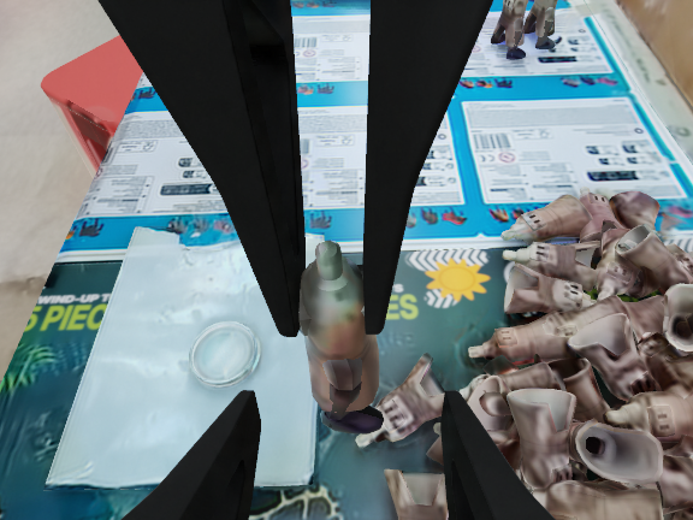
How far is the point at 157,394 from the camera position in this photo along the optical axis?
22.5 cm

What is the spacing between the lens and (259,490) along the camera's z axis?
0.201 metres

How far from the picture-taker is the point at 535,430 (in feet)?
0.546

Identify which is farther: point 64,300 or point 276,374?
point 64,300

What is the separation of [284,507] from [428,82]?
0.192m

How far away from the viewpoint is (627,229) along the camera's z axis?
24.5 cm

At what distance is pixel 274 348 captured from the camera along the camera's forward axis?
236 millimetres

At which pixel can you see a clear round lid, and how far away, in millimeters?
[217,344], 236 millimeters

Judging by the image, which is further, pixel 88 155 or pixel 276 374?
pixel 88 155

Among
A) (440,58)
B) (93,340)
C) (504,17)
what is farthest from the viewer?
(504,17)

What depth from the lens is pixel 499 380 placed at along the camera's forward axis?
189mm

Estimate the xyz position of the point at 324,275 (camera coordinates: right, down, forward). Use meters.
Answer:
(-0.004, 0.003, 0.089)

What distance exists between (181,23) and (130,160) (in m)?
0.304

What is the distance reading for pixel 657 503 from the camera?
14.2 centimetres

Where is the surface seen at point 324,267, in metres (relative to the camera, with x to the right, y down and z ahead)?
(-0.004, 0.002, 0.086)

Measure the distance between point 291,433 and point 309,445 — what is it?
1.0 centimetres

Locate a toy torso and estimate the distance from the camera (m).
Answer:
(658,414), 0.173 m

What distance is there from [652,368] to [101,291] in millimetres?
290

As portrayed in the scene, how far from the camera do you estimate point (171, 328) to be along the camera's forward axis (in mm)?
247
